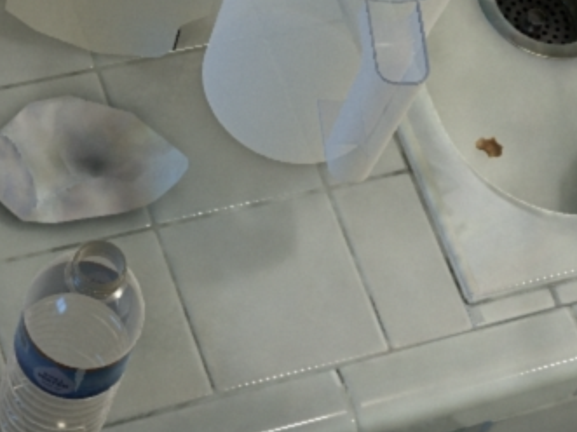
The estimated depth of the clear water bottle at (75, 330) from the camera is 1.27 m.
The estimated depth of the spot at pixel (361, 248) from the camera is 1.52 m.
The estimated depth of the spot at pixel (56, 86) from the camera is 1.52 m.
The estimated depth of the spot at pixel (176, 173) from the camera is 1.46 m.
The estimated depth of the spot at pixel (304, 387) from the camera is 1.46 m.
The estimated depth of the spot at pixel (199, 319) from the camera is 1.47 m.
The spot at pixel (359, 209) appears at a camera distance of 1.53 m.
